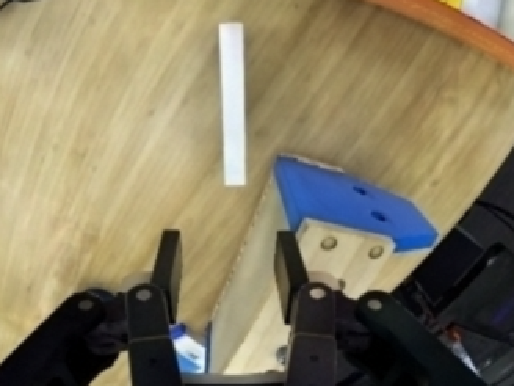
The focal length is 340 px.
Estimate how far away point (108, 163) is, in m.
0.310
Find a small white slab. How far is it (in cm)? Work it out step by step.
Location: (234, 121)
Edge pixels: (231, 22), (234, 185)
Span in pixels = √((234 - 231)² + (185 - 22)²) = 163 px
True span ≈ 10.0 cm
Distance = focal length × true span / span in pixels = 340 × 10.0 / 163 = 20.9 cm
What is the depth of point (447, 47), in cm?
26.0
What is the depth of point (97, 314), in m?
0.089
